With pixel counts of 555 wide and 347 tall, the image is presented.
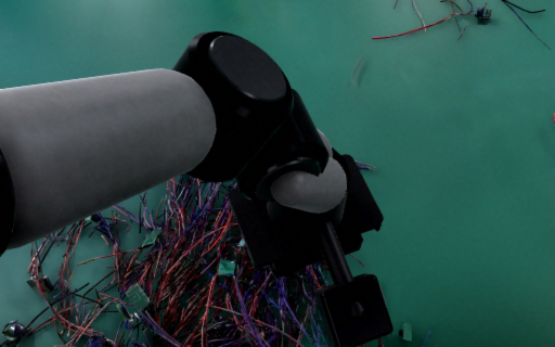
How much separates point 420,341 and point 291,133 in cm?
31.8

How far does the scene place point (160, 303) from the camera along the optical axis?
25.94 inches

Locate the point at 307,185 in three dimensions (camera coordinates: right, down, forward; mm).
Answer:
(17, 7, 403)

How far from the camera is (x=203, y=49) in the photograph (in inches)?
13.71

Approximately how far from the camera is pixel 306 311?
651 mm

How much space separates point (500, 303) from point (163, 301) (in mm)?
319

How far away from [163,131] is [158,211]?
462 millimetres

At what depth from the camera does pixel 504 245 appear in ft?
2.288

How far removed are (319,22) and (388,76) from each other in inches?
5.96

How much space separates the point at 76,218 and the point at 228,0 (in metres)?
0.799

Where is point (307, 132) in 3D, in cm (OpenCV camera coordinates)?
(1.7, -2.4, 40.1)

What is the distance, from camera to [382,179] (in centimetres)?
76.7

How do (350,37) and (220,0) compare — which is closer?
(350,37)

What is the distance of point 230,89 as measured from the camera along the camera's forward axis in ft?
1.116

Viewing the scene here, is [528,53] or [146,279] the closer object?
[146,279]

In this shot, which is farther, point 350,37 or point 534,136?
point 350,37

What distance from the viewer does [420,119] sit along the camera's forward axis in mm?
830

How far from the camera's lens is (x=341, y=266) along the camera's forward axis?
468 mm

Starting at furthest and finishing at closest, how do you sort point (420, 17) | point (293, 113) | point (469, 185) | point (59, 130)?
point (420, 17)
point (469, 185)
point (293, 113)
point (59, 130)

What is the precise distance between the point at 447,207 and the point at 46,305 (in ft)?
1.383

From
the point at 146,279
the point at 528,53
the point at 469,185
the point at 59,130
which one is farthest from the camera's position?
the point at 528,53

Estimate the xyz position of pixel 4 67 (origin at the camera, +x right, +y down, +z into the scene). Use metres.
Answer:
(-0.372, -0.144, 0.943)

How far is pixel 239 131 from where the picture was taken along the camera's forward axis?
34.5 cm
